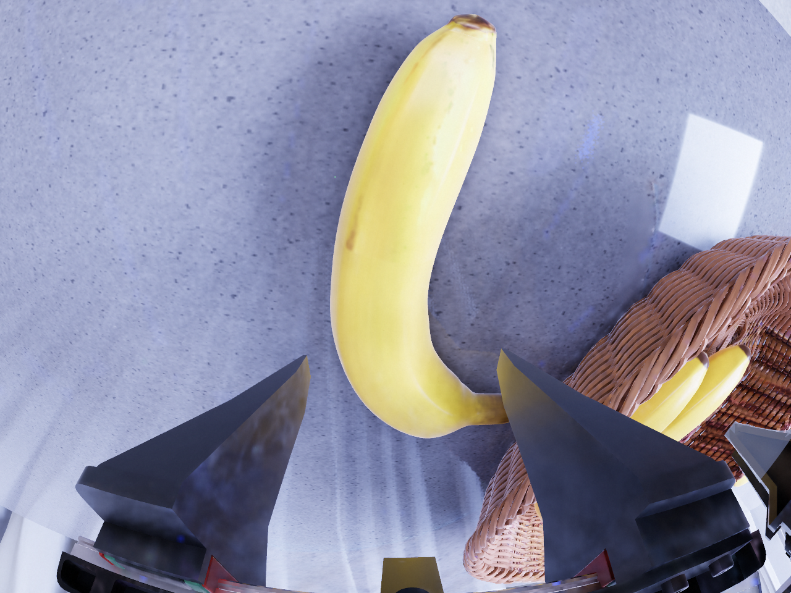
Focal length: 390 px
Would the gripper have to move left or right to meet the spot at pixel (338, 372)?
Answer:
left
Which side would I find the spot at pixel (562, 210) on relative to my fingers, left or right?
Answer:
right
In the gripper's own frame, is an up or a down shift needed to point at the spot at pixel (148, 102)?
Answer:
up
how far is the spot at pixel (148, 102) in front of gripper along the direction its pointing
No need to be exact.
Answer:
approx. 4 centimetres
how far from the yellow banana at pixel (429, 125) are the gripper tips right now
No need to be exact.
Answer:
approx. 8 centimetres
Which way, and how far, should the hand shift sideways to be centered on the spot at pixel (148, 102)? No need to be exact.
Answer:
10 centimetres to the left
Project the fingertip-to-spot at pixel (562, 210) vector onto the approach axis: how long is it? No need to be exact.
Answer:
approx. 6 centimetres
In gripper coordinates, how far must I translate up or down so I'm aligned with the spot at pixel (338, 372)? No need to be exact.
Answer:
5 centimetres down
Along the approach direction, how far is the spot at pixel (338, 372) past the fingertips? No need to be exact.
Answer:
approx. 5 centimetres
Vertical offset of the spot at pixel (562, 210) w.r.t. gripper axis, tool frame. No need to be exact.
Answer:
4 centimetres up
